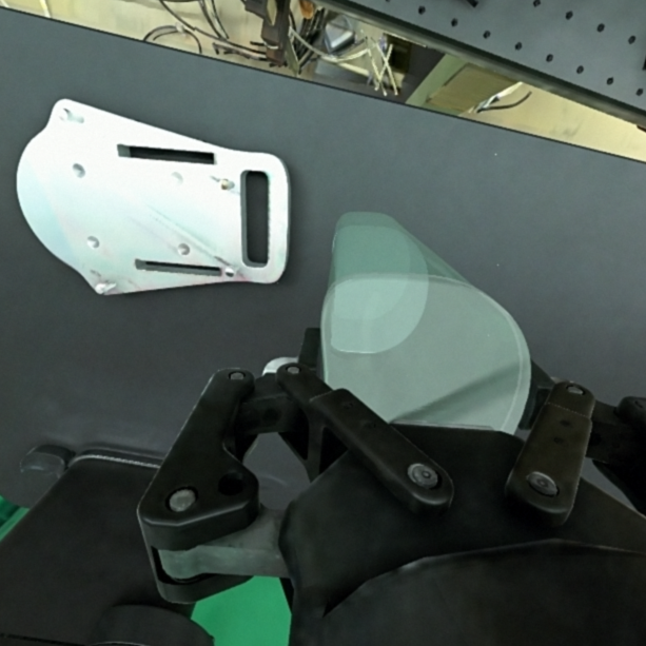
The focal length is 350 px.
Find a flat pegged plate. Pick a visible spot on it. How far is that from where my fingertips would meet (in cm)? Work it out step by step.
Where the fingertips would meet: at (403, 342), depth ≈ 17.2 cm
Flat pegged plate: at (129, 222), depth ≈ 36.7 cm
Forward = object depth − fingertip depth = 36.7 − 17.2 = 19.5 cm
Right of the fingertips ≈ -24.5 cm
Down from the fingertips ≈ -12.5 cm
Distance = √(forward² + right² + down²) = √(19.5² + (-24.5)² + (-12.5)²) = 33.7 cm
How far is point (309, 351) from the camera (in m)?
0.136
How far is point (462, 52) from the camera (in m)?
0.325
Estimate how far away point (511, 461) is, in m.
0.087
